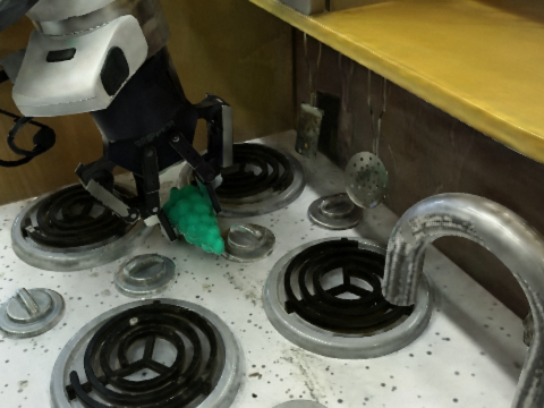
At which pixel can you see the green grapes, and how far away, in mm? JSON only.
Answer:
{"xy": [187, 207], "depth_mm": 531}

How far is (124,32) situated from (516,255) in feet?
0.91

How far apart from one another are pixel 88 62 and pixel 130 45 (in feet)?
0.12

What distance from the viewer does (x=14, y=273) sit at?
52.8cm

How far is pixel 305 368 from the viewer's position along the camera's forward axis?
0.43 m

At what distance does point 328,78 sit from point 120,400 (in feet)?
1.26

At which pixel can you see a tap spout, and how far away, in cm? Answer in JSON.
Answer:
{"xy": [507, 230], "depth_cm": 24.4}

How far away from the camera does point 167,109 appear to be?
1.494ft

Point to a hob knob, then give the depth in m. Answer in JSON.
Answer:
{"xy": [255, 239], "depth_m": 0.534}

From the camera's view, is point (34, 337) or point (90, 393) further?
point (34, 337)

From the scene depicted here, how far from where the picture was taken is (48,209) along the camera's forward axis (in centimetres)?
58.8

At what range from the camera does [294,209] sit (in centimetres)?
59.6

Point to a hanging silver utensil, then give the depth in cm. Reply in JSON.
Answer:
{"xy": [380, 190], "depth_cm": 48.7}

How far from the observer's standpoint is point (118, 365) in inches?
16.97

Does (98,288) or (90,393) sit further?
(98,288)

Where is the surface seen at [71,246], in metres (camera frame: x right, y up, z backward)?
(-0.178, -0.038, -0.534)

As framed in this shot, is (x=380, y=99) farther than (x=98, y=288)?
Yes

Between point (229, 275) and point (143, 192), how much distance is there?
0.346 ft

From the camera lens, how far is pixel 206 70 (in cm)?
64.6

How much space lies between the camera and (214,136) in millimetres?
529

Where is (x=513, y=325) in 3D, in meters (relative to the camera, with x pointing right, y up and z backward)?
(0.183, -0.092, -0.459)
